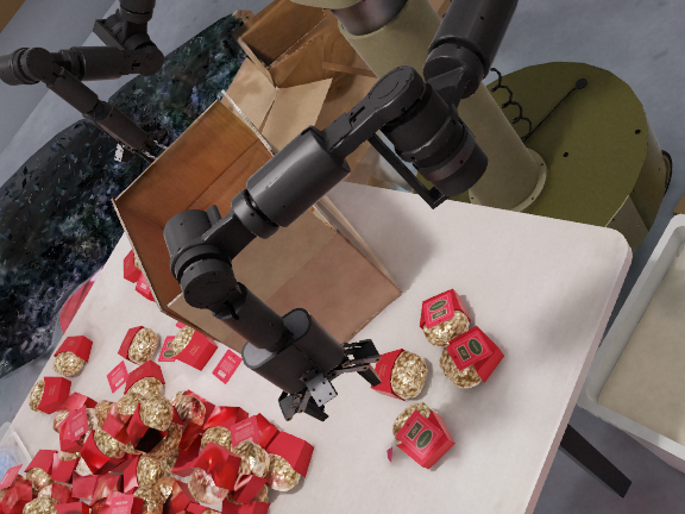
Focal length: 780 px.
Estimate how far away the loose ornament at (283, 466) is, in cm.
119.7
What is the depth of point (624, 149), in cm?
168.7
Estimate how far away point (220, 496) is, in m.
1.221
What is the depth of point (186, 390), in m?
1.454
